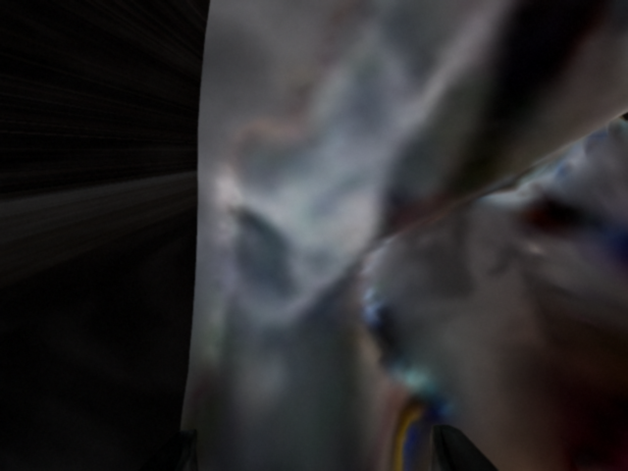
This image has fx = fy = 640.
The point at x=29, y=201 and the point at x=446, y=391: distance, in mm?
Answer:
132
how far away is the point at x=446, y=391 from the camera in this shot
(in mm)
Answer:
124
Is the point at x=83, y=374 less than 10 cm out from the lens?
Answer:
no
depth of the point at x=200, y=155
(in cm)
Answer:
10.6
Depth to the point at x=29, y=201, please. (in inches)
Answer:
7.3
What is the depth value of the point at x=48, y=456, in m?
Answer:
0.214
